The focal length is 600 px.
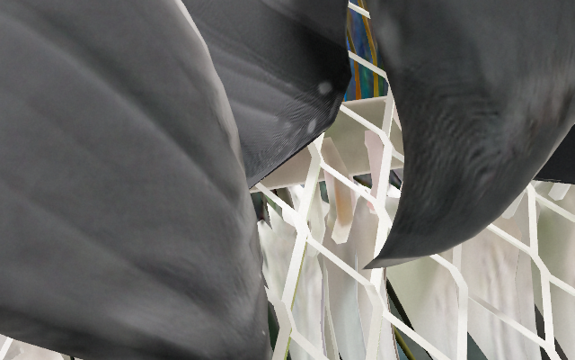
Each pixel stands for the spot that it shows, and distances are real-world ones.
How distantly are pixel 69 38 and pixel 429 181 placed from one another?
0.080 m

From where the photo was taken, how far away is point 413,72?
0.120 meters

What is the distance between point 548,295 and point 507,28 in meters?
0.078

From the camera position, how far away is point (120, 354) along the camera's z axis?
0.081 m

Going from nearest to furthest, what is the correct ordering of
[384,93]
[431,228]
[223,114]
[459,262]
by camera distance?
[223,114] < [431,228] < [459,262] < [384,93]

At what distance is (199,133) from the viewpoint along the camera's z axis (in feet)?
0.332

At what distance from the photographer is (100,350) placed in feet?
0.267

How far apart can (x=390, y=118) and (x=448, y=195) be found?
0.079 meters

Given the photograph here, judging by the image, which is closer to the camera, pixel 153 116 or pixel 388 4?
pixel 153 116

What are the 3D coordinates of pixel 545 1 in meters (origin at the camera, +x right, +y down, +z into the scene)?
(0.054, -0.037, 0.126)

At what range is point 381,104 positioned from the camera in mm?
264

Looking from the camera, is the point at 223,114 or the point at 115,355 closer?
the point at 115,355

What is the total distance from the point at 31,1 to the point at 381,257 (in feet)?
0.320

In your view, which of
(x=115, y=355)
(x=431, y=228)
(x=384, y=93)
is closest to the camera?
(x=115, y=355)

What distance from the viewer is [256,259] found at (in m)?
0.102

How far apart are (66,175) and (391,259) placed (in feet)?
0.296

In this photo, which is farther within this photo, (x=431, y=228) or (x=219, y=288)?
(x=431, y=228)

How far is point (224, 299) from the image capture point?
3.49 inches

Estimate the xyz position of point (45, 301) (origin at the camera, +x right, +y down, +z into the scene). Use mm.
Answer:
(-33, 16, 81)

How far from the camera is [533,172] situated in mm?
135

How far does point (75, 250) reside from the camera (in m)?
0.083

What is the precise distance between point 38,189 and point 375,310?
0.097m

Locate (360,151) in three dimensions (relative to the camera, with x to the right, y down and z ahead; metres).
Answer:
(0.031, -0.012, 0.254)
